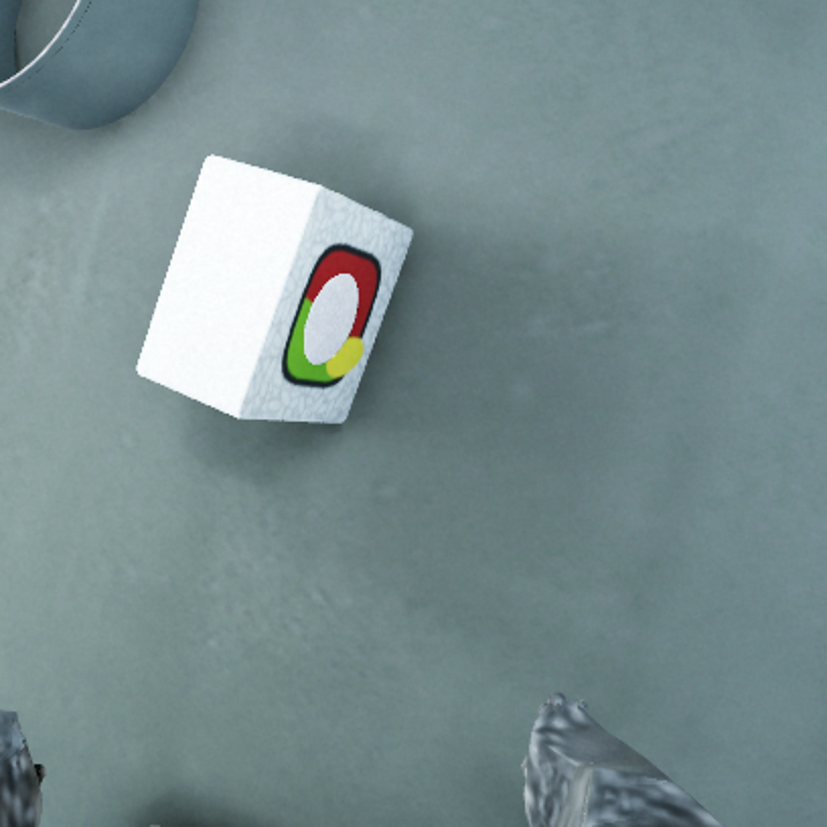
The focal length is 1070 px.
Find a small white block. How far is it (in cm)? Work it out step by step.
Pixel: (223, 335)
Edge pixels: (235, 417), (313, 184)
Size in pixels = sqrt((313 - 235)^2 + (417 - 184)^2) = 246 px
True size ≈ 3.7 cm
Depth = focal length * true size / size in pixels = 1070 * 3.7 / 246 = 16.1 cm
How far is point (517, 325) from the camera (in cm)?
17.8
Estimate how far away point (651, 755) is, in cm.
17.3
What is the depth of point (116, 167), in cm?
21.5
